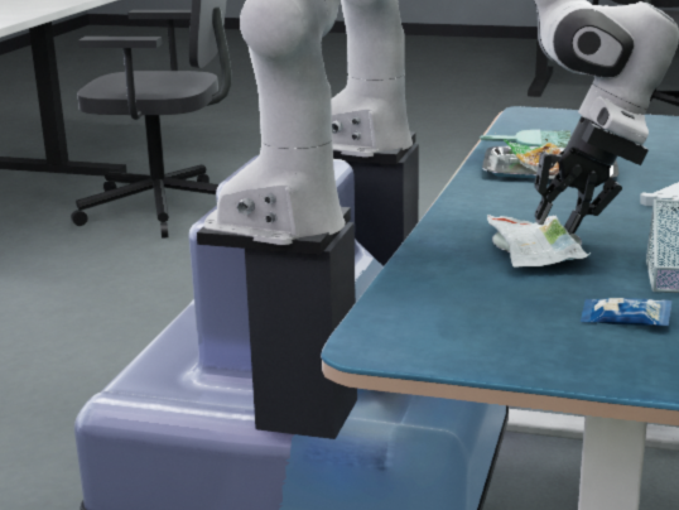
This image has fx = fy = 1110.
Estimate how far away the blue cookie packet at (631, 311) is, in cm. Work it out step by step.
Physical span ≈ 11.1 cm
Endpoints: (583, 309), (669, 314)
Apparent span = √((669 - 583)² + (314 - 309)²) = 86 px
Depth = focal length · physical span / apparent span = 1110 · 11.1 / 86 = 143.3 cm
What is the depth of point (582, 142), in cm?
161.7
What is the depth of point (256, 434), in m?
1.896
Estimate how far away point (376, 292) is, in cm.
154.6
